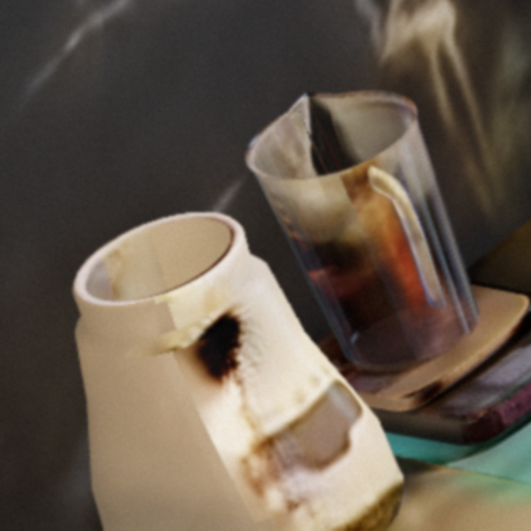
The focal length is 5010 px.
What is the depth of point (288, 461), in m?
3.058
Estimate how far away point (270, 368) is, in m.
3.070
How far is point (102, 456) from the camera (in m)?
3.115
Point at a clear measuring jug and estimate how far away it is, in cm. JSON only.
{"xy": [386, 208], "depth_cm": 317.0}
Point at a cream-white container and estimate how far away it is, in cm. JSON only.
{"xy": [196, 415], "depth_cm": 305.0}
